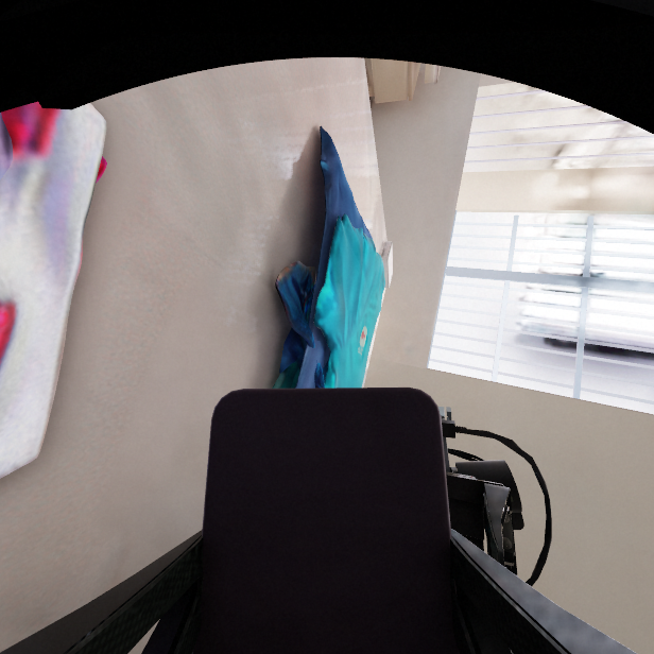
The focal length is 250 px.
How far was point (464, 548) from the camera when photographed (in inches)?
2.48

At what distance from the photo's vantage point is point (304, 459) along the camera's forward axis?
0.245 ft

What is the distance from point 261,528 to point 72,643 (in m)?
0.041

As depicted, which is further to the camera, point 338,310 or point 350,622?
point 338,310

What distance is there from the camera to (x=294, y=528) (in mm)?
70

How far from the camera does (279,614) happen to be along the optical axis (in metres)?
0.064

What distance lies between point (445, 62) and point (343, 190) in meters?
0.333

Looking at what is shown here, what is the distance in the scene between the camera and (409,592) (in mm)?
64

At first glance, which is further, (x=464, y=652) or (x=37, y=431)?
(x=37, y=431)

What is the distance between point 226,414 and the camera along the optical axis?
0.262 feet

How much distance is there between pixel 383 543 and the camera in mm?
67

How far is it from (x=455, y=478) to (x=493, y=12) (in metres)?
0.297

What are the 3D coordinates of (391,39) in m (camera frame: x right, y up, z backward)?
(0.003, 0.013, -0.013)

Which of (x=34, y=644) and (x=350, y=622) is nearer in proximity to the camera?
(x=34, y=644)

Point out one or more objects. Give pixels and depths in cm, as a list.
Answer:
- turquoise shirt (361, 262): 34.5 cm

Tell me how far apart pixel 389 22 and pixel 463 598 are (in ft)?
0.359

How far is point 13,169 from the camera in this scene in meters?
0.084

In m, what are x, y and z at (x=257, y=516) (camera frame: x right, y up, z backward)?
(-0.020, -0.059, -0.071)
